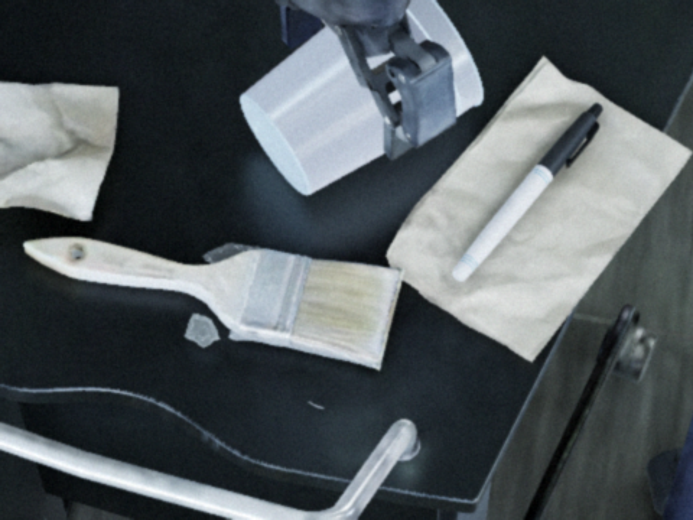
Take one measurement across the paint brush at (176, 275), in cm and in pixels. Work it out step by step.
Physical span ≈ 20.7 cm
Endpoints: (24, 244), (391, 319)
Apparent span = √((391 - 24)² + (319 - 244)²) = 375 px
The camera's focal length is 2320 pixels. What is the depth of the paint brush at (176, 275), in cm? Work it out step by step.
Depth = focal length · physical span / apparent span = 2320 · 20.7 / 375 = 128.1 cm
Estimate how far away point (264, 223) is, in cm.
130.7
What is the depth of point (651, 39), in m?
1.378
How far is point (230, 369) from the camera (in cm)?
126.1
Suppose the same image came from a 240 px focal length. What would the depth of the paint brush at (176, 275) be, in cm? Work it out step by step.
Depth = focal length · physical span / apparent span = 240 · 20.7 / 375 = 13.2 cm
